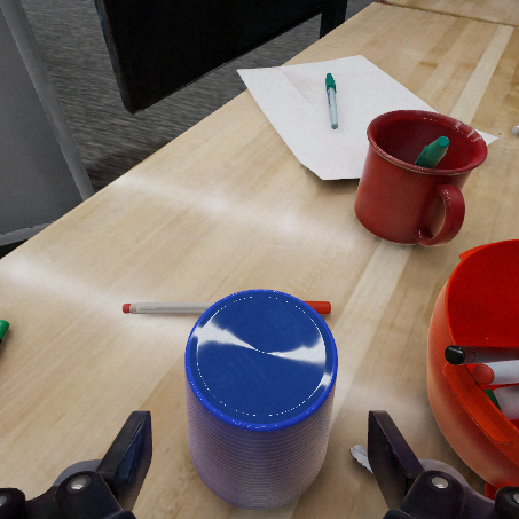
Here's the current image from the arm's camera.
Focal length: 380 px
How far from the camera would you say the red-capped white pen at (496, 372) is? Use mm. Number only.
154
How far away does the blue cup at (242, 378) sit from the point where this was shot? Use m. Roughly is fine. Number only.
0.15
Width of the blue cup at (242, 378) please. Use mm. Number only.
59
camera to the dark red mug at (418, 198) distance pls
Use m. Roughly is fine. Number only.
0.29
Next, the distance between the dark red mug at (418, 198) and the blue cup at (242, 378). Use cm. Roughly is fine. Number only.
21
